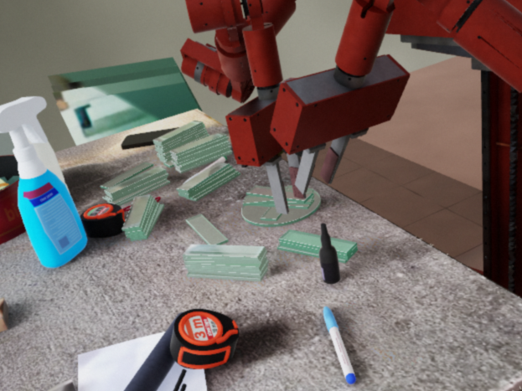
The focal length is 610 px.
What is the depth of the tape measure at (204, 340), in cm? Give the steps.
Actual span ≈ 7.4 cm
Endpoints: (172, 334), (235, 346)
Apparent span = √((235 − 172)² + (346 − 334)²) = 64 px
Distance = focal length × actual span / apparent span = 610 × 7.4 / 64 = 70.5 cm
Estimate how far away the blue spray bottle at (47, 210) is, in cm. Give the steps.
Actual span ≈ 14.9 cm
Endpoints: (35, 177), (67, 261)
Apparent span = √((67 − 35)² + (261 − 177)²) = 90 px
Distance = focal length × actual span / apparent span = 610 × 14.9 / 90 = 101.0 cm
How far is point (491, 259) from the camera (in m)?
1.433
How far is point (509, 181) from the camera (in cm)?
133.3
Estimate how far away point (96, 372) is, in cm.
75.2
